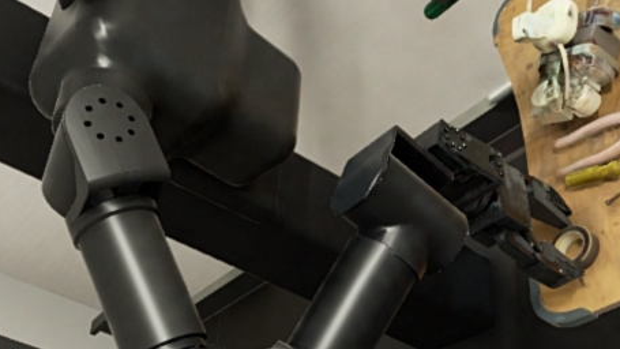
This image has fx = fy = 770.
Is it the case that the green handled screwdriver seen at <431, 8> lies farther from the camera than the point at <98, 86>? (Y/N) Y.
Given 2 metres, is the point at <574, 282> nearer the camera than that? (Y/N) Y.
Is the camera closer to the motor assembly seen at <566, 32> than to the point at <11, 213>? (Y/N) Y.
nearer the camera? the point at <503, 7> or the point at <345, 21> The point at <503, 7>.
